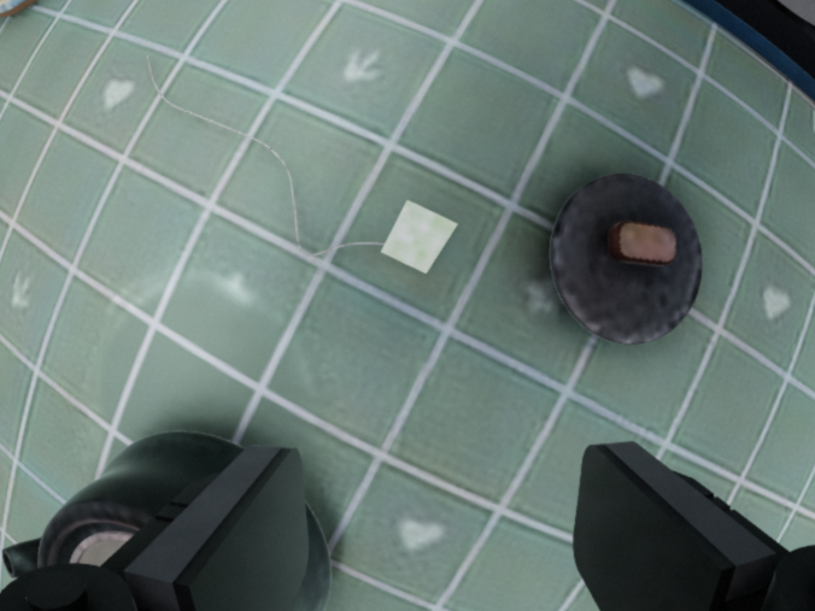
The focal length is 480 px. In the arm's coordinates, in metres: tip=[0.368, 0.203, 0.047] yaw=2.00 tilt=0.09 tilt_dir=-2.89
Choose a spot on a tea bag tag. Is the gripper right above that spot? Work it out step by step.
Tea bag tag: pixel (424, 230)
Going straight down, the gripper lands at: (425, 399)
Gap right in the picture ≈ -0.001 m
Gap up in the picture ≈ 0.059 m
Picture right, in the arm's axes = (cos(yaw), sin(yaw)) = (cos(2.00), sin(2.00)) = (-0.416, 0.909)
Picture up, in the arm's axes = (-sin(yaw), cos(yaw)) = (-0.909, -0.416)
Move = gap right × picture right + gap up × picture up = -0.001 × (-0.416, 0.909) + 0.059 × (-0.909, -0.416) = (-0.053, -0.025) m
Target = tip + move = (0.368, 0.203) + (-0.053, -0.025) = (0.315, 0.178) m
Length of the move = √((-0.053)² + (-0.025)²) = 0.059 m
Lined up (within 0.02 m)? 0.059 ≥ 0.02, so no
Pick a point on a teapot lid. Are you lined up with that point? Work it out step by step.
Teapot lid: pixel (629, 297)
Going straight down, the gripper lands at: (425, 399)
Gap right in the picture ≈ 0.069 m
Gap up in the picture ≈ 0.035 m
Picture right, in the arm's axes = (cos(yaw), sin(yaw)) = (cos(2.00), sin(2.00)) = (-0.416, 0.909)
Picture up, in the arm's axes = (-sin(yaw), cos(yaw)) = (-0.909, -0.416)
Move = gap right × picture right + gap up × picture up = 0.069 × (-0.416, 0.909) + 0.035 × (-0.909, -0.416) = (-0.061, 0.048) m
Target = tip + move = (0.368, 0.203) + (-0.061, 0.048) = (0.307, 0.251) m
Length of the move = √((-0.061)² + 0.048²) = 0.078 m
Lined up (within 0.02 m)? 0.078 ≥ 0.02, so no
